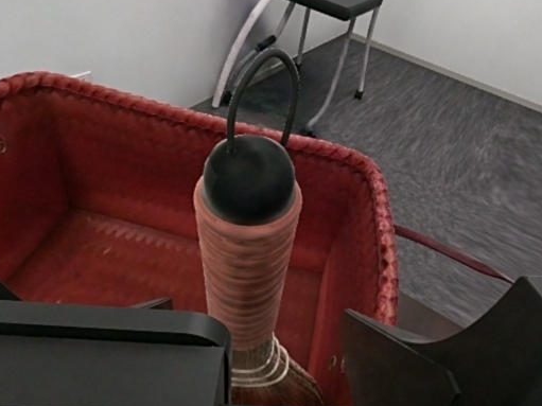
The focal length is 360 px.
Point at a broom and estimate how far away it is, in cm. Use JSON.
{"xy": [246, 274], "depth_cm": 9.7}
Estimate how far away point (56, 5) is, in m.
1.143
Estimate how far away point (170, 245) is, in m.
0.443
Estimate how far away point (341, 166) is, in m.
0.355
